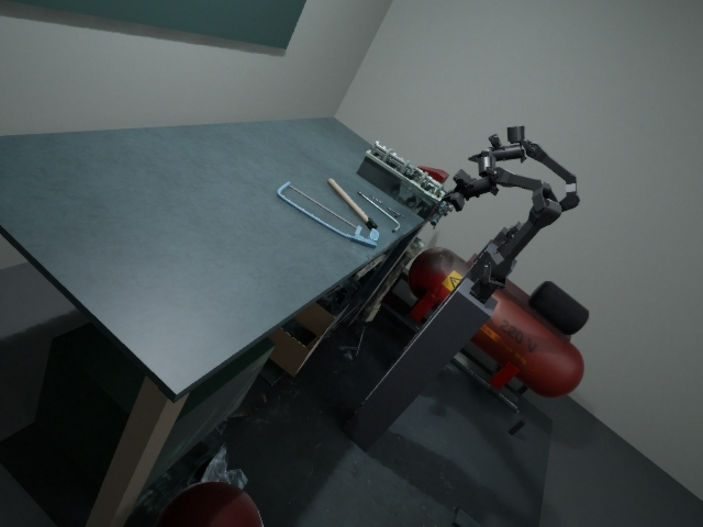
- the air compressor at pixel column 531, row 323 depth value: 2.47 metres
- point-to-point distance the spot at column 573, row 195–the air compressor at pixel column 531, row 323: 0.90 metres
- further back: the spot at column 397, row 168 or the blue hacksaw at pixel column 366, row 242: the spot at column 397, row 168
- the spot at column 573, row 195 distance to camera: 1.80 metres
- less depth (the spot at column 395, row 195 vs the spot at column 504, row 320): the spot at column 395, row 195
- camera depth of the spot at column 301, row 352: 1.70 metres
